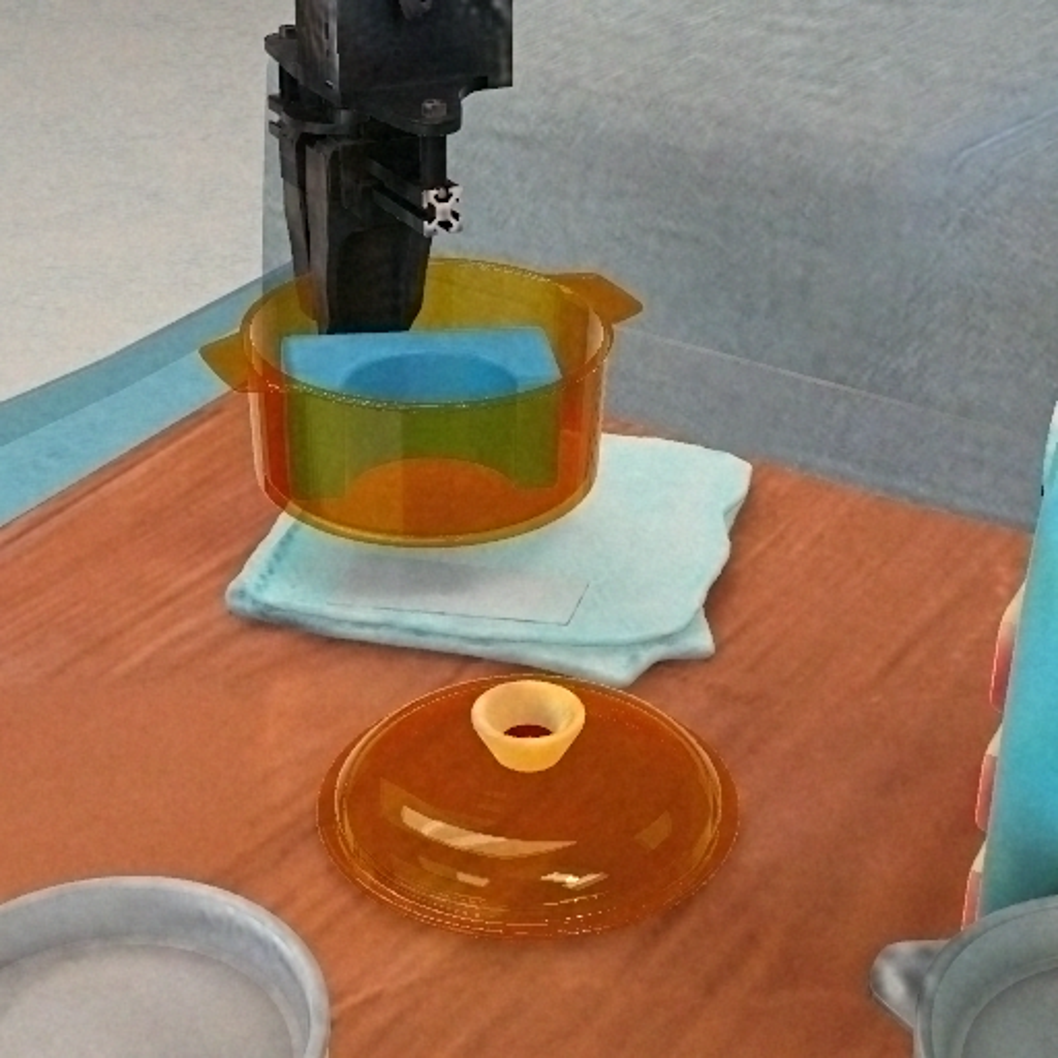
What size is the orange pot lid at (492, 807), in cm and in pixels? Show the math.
Physical size: about 8.8 cm
Opposite edges: (316, 807), (739, 807)
Size in the image = 739 - 316 = 423 px
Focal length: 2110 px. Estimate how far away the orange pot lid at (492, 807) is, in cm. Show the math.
Distance from the camera = focal length * physical size / size in the image = 2110 * 8.8 / 423 = 43.9 cm
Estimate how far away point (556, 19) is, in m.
0.710
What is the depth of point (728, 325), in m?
0.685
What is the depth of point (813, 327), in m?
0.669
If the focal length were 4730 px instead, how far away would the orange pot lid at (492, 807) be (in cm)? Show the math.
Distance from the camera = focal length * physical size / size in the image = 4730 * 8.8 / 423 = 98.4 cm
